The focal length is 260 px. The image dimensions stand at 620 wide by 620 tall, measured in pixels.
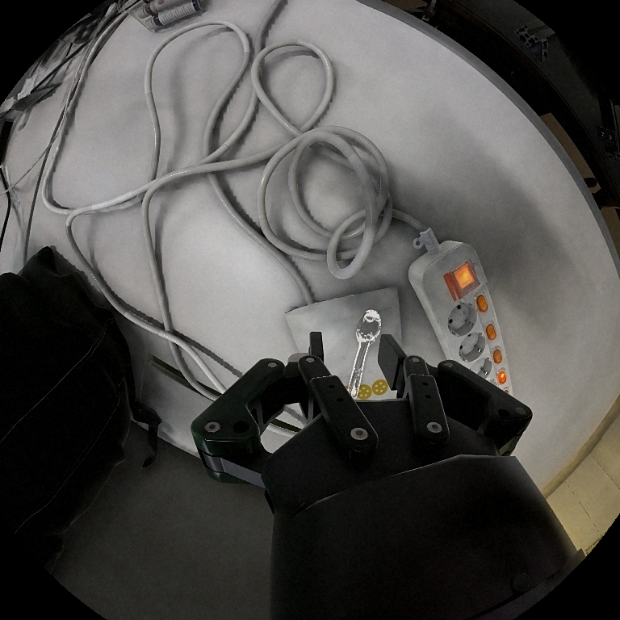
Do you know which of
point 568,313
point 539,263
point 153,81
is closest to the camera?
point 153,81

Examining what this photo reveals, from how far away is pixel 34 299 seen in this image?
7.13 inches

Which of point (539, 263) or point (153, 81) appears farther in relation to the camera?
point (539, 263)

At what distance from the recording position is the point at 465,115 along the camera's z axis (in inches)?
7.92

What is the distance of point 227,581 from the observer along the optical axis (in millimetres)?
191

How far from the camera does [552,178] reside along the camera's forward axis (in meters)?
0.21

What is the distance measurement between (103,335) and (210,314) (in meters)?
0.15

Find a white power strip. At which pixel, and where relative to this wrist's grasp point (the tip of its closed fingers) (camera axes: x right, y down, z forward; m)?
[450,291], offset (0.113, -0.043, 0.058)

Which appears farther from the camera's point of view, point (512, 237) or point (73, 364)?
point (512, 237)

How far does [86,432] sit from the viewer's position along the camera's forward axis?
0.16 metres

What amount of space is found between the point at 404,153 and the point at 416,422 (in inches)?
10.24

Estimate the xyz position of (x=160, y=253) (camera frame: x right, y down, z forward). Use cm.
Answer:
(-17.5, -6.5, 25.8)

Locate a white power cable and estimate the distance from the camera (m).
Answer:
(147, 190), 0.199 m

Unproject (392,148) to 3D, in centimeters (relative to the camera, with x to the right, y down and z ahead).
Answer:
(8.7, -17.0, 22.2)

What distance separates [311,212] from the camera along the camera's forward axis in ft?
0.81

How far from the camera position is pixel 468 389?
0.10 metres

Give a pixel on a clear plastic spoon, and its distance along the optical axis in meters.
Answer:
[364, 328], 0.273 meters

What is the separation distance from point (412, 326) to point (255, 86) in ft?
1.03

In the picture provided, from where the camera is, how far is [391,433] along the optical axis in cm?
7.8

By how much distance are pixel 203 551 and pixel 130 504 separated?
12.3 centimetres
